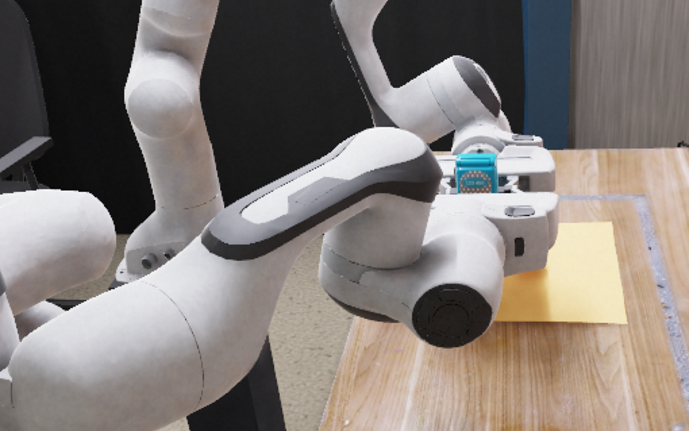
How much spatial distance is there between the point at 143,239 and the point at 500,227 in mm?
759

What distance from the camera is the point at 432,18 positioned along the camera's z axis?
284.3cm

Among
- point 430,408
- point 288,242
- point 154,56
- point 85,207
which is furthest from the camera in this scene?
point 154,56

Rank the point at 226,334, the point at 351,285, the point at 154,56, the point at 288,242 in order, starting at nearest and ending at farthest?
the point at 226,334 < the point at 288,242 < the point at 351,285 < the point at 154,56

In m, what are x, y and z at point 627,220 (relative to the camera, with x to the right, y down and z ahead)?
(0.498, 0.010, 1.471)

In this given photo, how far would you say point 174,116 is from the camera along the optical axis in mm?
1225

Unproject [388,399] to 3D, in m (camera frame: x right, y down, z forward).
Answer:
(0.059, 0.248, 1.123)

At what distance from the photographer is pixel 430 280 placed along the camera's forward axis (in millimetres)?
742

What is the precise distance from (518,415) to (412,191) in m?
0.46

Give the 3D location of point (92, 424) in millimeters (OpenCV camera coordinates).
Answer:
(-166, 138, 547)

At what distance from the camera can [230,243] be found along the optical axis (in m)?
0.63

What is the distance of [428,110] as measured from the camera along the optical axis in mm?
1221

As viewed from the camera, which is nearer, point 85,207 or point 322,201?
point 322,201

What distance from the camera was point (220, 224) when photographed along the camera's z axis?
0.65 meters

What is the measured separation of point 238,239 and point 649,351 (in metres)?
0.74

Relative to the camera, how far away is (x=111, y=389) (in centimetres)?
55.1

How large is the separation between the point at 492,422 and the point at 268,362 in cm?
65.4

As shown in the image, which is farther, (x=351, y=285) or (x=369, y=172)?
(x=351, y=285)

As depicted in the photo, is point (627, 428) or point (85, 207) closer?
point (85, 207)

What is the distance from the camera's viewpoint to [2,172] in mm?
2450

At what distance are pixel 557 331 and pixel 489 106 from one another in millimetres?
343

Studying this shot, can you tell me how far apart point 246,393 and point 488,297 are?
874mm

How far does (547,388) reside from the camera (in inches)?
43.59
